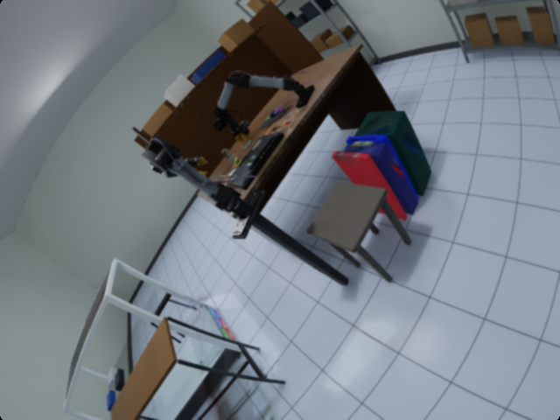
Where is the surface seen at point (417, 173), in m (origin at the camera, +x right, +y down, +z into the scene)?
(0.766, -0.202, 1.172)

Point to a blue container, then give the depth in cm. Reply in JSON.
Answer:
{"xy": [351, 140], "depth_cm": 116.6}

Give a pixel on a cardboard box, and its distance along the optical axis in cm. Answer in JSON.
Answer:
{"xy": [231, 40], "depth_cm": 142.5}

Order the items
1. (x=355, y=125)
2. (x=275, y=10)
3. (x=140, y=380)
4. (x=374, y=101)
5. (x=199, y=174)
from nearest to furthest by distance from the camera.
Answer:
(x=199, y=174)
(x=140, y=380)
(x=275, y=10)
(x=374, y=101)
(x=355, y=125)

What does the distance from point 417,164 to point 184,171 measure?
1166mm

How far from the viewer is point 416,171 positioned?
45.80 inches

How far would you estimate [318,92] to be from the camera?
1217mm

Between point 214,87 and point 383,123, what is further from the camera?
point 214,87

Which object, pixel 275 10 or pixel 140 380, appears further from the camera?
pixel 275 10

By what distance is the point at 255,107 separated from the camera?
1.80 metres

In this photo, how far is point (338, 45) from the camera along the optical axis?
2294 millimetres

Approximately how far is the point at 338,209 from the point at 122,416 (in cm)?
170.7

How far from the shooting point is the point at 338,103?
6.404 feet

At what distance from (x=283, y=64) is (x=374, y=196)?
156.7cm

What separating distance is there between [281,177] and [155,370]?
164.7cm

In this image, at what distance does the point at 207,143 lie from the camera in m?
1.67

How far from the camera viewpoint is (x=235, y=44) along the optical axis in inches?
56.84

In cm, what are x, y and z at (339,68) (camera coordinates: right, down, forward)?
(35.6, -83.9, 122.4)

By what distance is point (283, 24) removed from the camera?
1.40 meters
